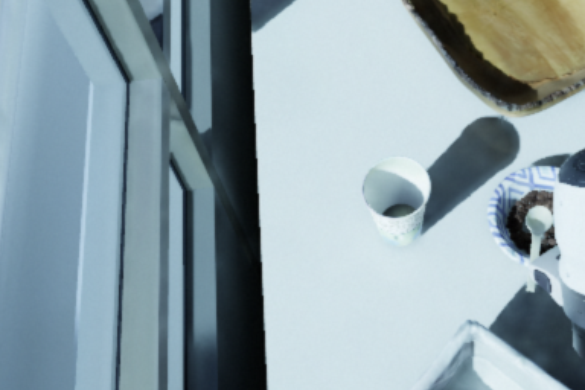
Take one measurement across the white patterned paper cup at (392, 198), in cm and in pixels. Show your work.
Actual size ~ 8.4 cm
Edge pixels: (361, 190), (424, 207)
Size in pixels = sqrt((424 - 361)**2 + (207 - 190)**2) = 65 px
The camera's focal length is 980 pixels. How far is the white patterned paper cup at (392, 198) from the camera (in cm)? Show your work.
Distance from the camera = focal length * actual size / size in pixels = 980 * 8.4 / 65 = 126.6 cm
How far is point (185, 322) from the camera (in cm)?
157.7
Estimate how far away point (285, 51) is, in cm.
150.4
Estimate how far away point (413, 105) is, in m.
1.44
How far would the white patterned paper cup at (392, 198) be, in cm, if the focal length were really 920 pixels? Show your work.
Distance from the camera = focal length * actual size / size in pixels = 920 * 8.4 / 65 = 118.9 cm
